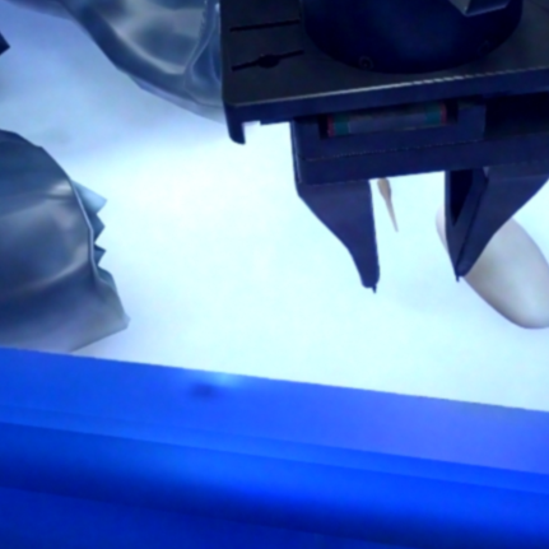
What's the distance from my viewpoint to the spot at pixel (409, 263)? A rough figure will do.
Approx. 0.36 m
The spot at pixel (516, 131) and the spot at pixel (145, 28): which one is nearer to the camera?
The spot at pixel (516, 131)
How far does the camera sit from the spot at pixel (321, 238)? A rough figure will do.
Approx. 0.37 m
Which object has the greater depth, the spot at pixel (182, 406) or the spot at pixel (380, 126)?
The spot at pixel (380, 126)
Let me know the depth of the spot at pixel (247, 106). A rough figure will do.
Approx. 0.25 m
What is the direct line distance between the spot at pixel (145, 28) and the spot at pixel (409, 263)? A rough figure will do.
Approx. 0.15 m
